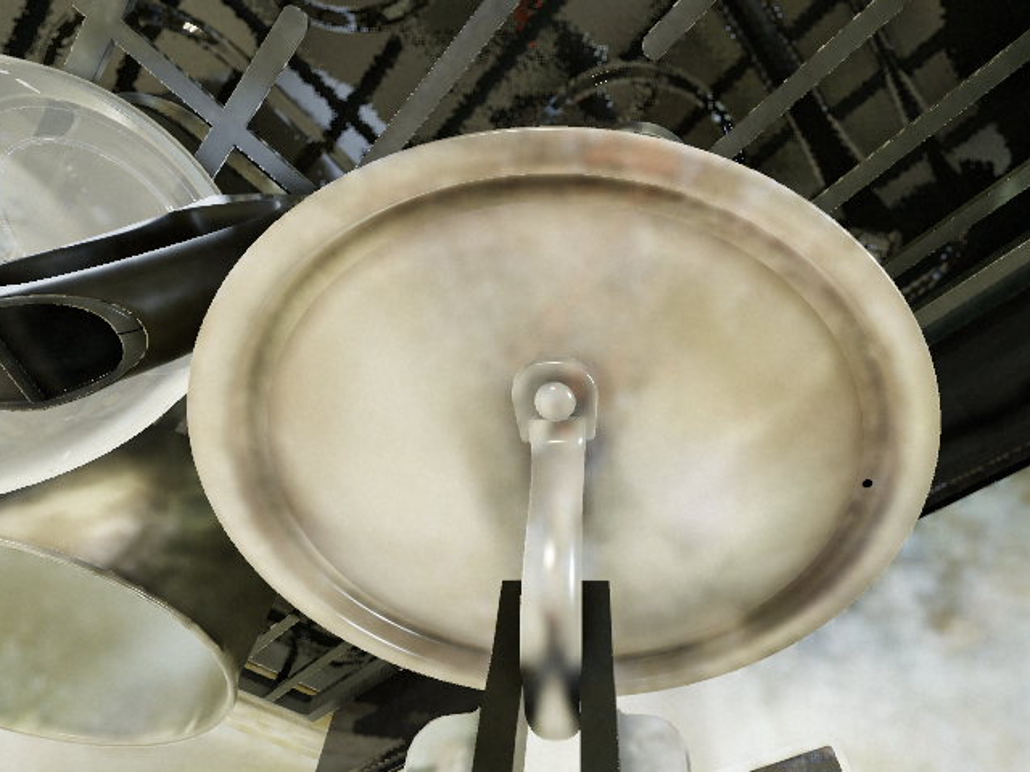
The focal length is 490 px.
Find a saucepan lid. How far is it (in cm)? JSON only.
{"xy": [602, 375], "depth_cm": 10.8}
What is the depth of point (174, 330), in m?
0.13
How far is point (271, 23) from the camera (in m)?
0.24
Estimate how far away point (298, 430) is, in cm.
12.7
